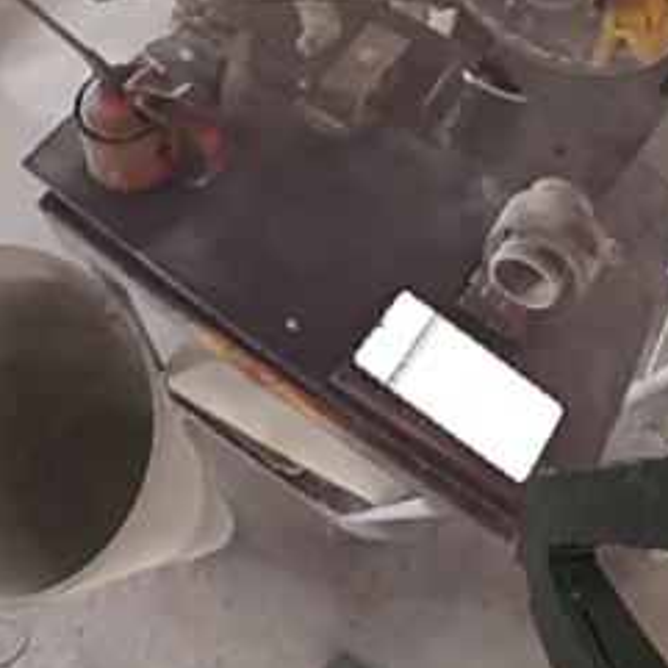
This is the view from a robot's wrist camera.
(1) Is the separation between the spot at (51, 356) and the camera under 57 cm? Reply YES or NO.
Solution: YES
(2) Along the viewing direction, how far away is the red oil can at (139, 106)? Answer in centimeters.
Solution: about 35.7 cm
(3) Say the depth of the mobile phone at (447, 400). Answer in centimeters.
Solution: about 41.8 cm
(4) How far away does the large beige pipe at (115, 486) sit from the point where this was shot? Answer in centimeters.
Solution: about 54.8 cm
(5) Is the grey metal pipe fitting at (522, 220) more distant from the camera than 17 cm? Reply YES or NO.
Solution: YES
